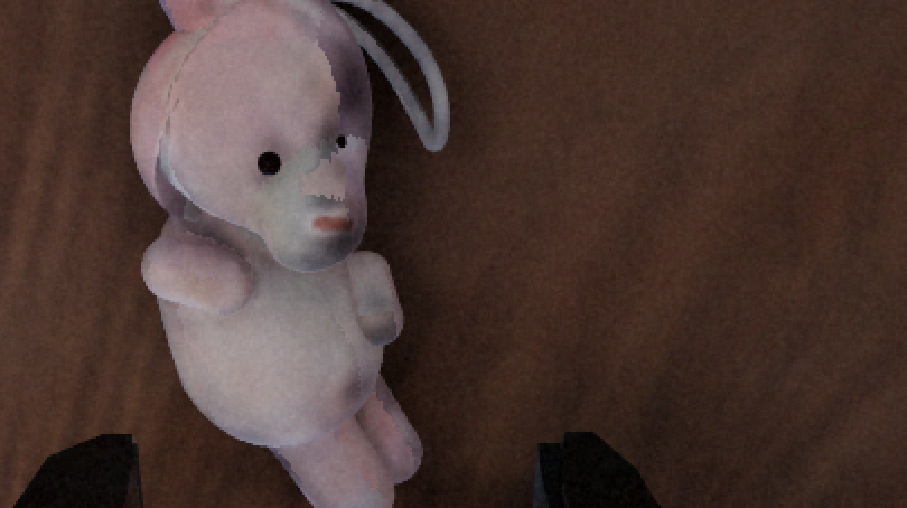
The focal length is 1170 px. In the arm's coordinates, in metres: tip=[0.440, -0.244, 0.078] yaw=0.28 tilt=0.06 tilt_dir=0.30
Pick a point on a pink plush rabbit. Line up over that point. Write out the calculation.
Pink plush rabbit: pixel (281, 341)
Where the gripper would land: (326, 394)
Offset right in the picture ~ -0.007 m
Offset up in the picture ~ 0.009 m
Picture right, in the arm's axes = (cos(yaw), sin(yaw)) = (cos(0.28), sin(0.28)) = (0.961, 0.276)
Picture up, in the arm's axes = (-sin(yaw), cos(yaw)) = (-0.276, 0.961)
Move = offset right * picture right + offset up * picture up = -0.007 * (0.961, 0.276) + 0.009 * (-0.276, 0.961) = (-0.009, 0.007) m
New position = tip + move = (0.440, -0.244) + (-0.009, 0.007) = (0.431, -0.237) m
Distance to move = sqrt((-0.009)**2 + 0.007**2) = 0.011 m
Lined up already (within 0.02 m)? 0.011 < 0.02, so yes
